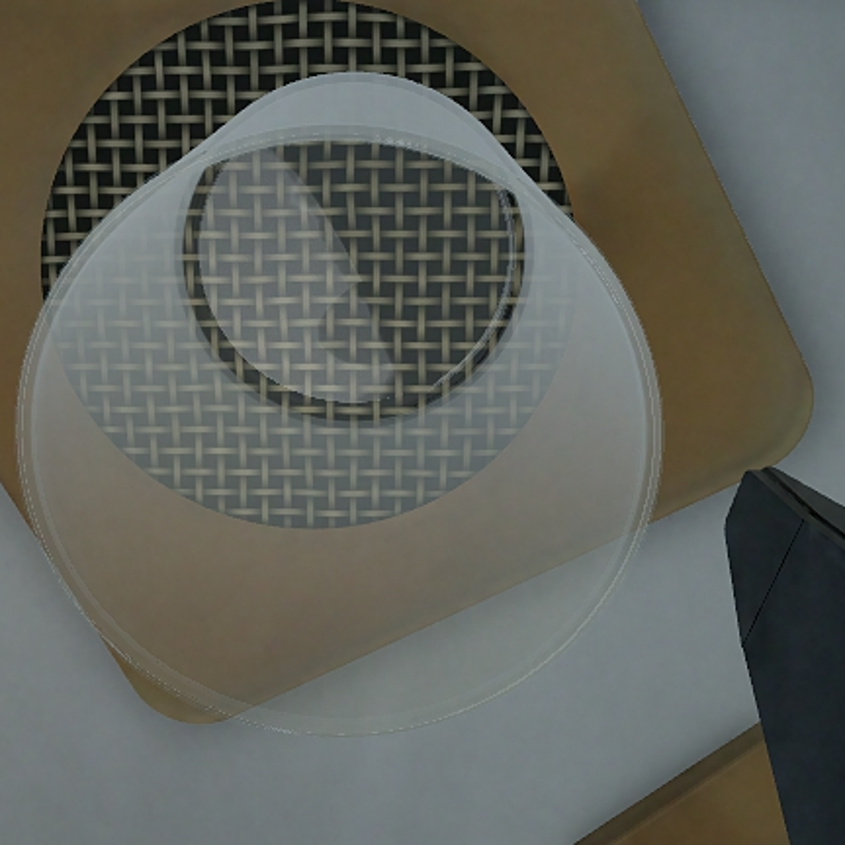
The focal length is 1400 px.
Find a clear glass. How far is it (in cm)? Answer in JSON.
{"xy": [306, 304], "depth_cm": 26.1}
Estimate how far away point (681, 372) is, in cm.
26.4
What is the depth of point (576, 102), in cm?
25.0
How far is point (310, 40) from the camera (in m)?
0.250
